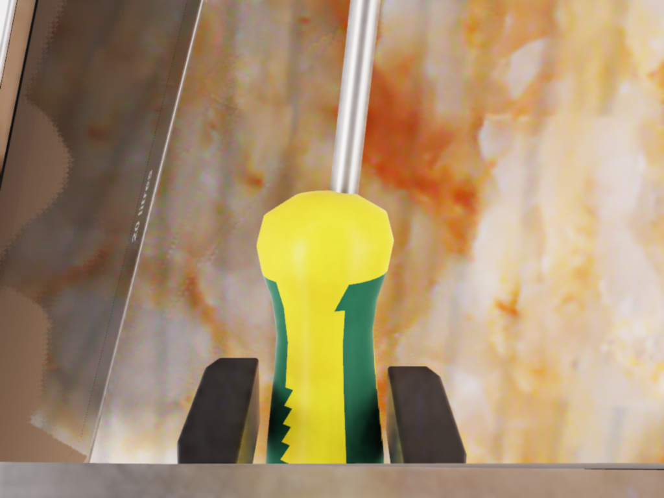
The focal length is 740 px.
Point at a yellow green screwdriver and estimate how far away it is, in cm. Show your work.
Location: (339, 228)
Edges: (260, 231), (391, 231)
Apparent size = 391 - 260 = 131 px
Physical size ~ 2.5 cm
Distance = focal length * physical size / apparent size = 740 * 2.5 / 131 = 14.1 cm
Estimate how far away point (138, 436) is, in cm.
52.5
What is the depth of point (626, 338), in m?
0.499
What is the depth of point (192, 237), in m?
0.492
